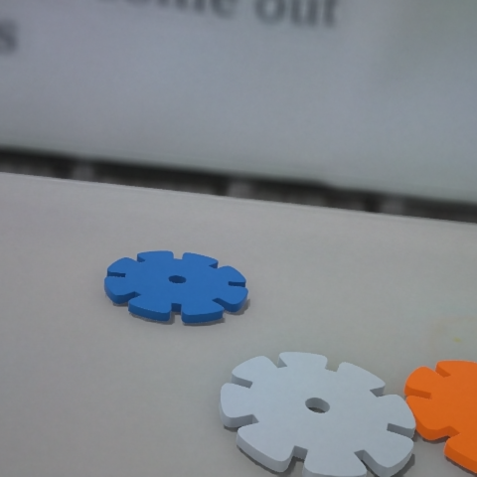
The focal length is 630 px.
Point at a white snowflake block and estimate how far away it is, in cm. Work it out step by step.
Pixel: (329, 449)
Edges: (218, 403), (415, 428)
Size in pixels = sqrt((415 - 218)^2 + (428 - 403)^2) = 199 px
True size ≈ 3.3 cm
Distance from the camera = focal length * true size / size in pixels = 630 * 3.3 / 199 = 10.4 cm
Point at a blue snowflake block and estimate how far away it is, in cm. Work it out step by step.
Pixel: (213, 291)
Edges: (104, 281), (248, 291)
Size in pixels = sqrt((248 - 104)^2 + (291 - 281)^2) = 144 px
True size ≈ 3.3 cm
Distance from the camera = focal length * true size / size in pixels = 630 * 3.3 / 144 = 14.4 cm
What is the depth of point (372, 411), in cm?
10.7
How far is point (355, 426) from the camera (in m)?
0.103
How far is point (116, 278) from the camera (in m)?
0.142
